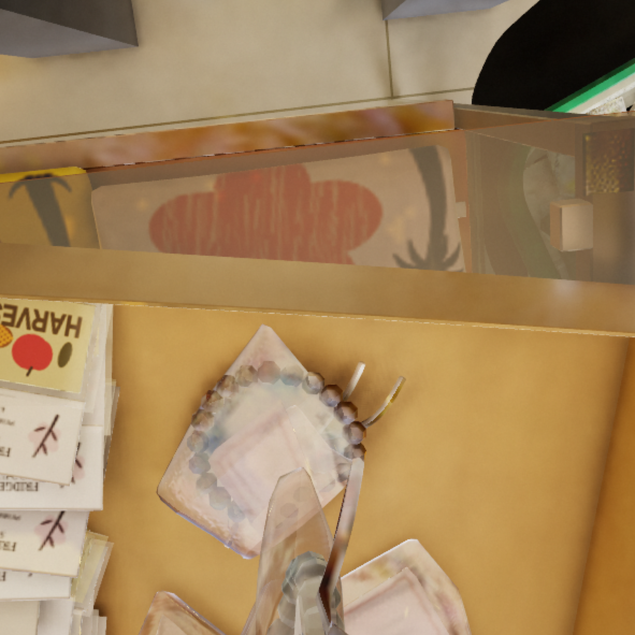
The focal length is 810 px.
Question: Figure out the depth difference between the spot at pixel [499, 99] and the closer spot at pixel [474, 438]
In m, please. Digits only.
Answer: 0.362

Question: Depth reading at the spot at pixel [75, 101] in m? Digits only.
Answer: 1.082

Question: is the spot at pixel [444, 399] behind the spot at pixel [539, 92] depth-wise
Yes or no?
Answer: No.

